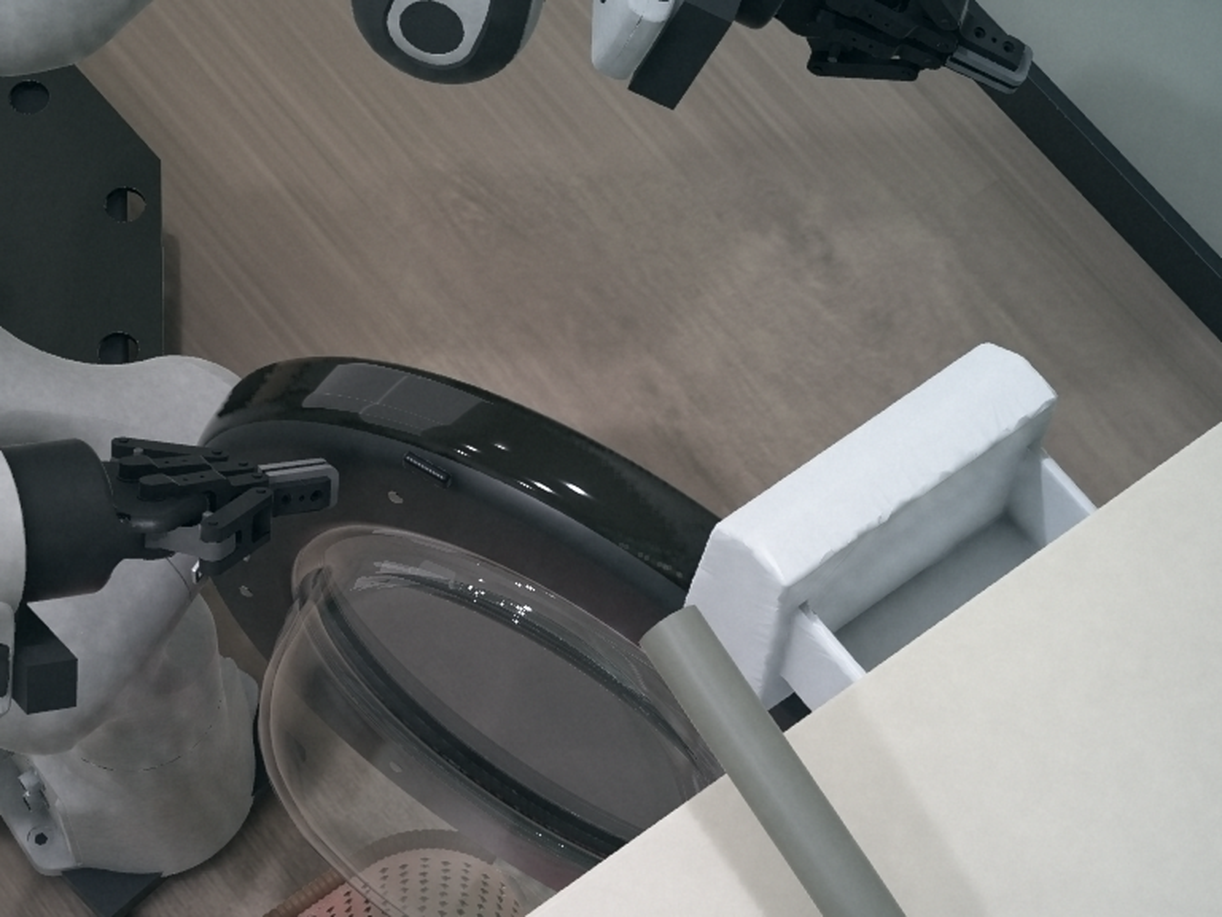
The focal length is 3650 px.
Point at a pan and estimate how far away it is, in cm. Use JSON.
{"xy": [774, 799], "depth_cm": 131.9}
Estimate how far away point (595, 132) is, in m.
2.635
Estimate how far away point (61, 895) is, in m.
2.349
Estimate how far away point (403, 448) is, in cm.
177.2
